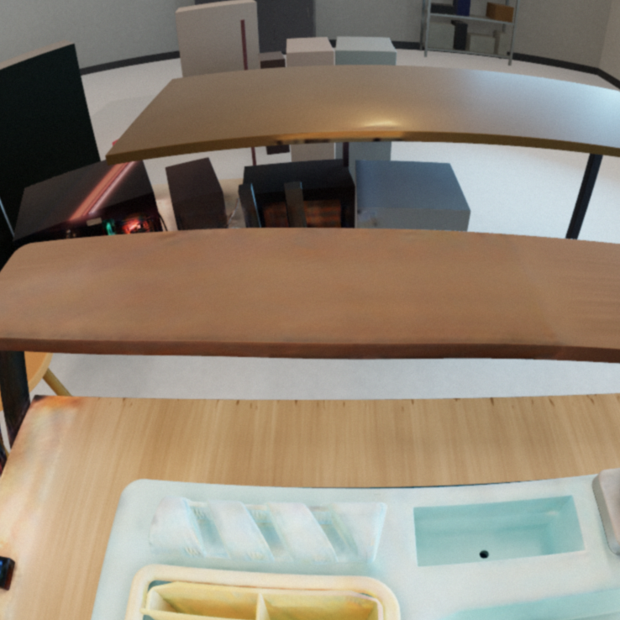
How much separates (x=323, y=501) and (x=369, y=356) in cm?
10.7

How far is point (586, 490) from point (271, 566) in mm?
178

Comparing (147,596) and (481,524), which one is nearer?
(147,596)

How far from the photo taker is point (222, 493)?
24.2cm

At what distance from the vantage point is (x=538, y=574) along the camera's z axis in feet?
0.63

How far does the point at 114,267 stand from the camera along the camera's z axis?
386 mm

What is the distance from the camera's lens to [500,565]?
0.20 meters

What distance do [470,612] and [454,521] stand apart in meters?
0.06

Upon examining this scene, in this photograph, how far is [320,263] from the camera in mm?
371

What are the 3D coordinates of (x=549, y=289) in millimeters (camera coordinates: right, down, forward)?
(184, -19, 338)

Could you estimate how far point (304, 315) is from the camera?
326mm

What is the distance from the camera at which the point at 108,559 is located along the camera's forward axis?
212mm

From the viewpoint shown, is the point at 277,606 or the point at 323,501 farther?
the point at 323,501

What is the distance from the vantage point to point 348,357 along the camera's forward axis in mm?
312

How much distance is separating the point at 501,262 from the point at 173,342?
0.26 m

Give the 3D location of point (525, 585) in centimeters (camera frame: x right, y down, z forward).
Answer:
(10.4, 13.3, 18.9)

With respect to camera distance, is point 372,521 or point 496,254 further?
point 496,254
